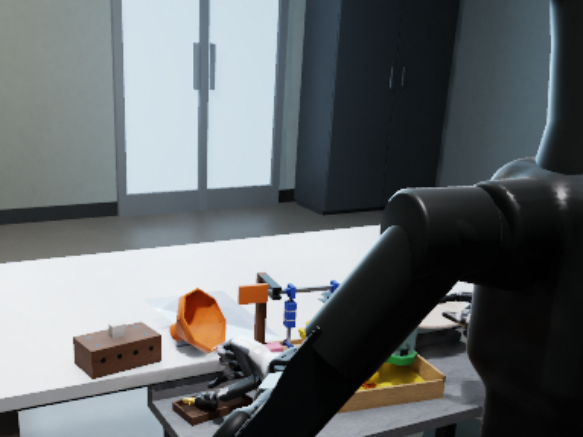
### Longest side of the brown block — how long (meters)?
0.15

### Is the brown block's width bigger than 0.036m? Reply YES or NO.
YES

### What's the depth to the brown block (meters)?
1.25

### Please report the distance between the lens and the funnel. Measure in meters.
1.38

